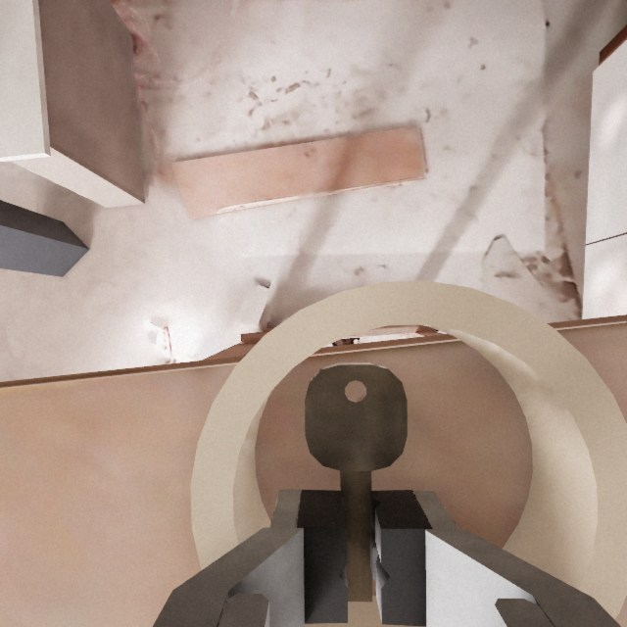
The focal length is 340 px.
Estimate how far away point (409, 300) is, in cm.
7.0
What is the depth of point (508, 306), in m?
0.070
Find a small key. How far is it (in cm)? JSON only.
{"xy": [350, 438], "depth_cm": 7.8}
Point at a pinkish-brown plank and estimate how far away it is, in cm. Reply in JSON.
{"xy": [350, 167], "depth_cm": 117.1}
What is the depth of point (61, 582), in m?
0.096
